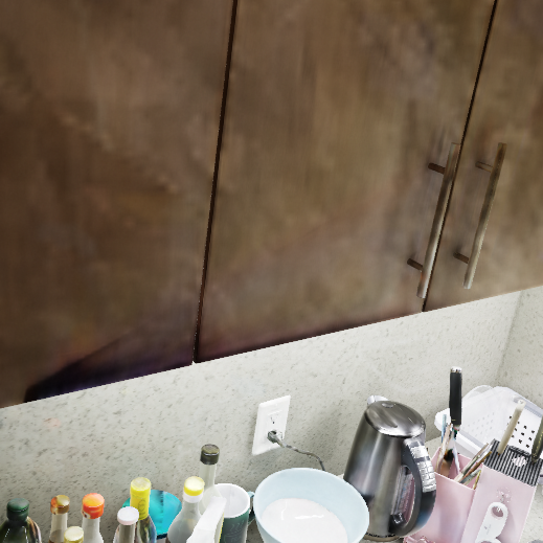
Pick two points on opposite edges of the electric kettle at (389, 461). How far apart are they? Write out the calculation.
Actual span ≈ 25.8 cm
Edge pixels: (389, 400), (389, 535)
Apparent span = 535 − 400 = 135 px
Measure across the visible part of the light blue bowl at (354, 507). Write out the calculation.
Actual span ≈ 21.4 cm
Edge pixels: (255, 516), (369, 516)
Apparent span = 369 − 255 = 114 px
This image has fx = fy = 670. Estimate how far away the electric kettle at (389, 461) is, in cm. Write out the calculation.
Depth = focal length × actual span ÷ apparent span = 670 × 25.8 ÷ 135 = 128.0 cm
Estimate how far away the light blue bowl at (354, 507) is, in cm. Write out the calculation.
Depth = focal length × actual span ÷ apparent span = 670 × 21.4 ÷ 114 = 125.8 cm
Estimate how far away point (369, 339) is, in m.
1.373
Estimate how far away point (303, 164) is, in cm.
72.0
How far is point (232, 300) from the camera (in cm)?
72.8
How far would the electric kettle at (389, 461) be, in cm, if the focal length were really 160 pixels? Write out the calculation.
Depth = focal length × actual span ÷ apparent span = 160 × 25.8 ÷ 135 = 30.6 cm
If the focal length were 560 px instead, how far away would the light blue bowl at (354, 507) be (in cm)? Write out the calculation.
Depth = focal length × actual span ÷ apparent span = 560 × 21.4 ÷ 114 = 105.1 cm
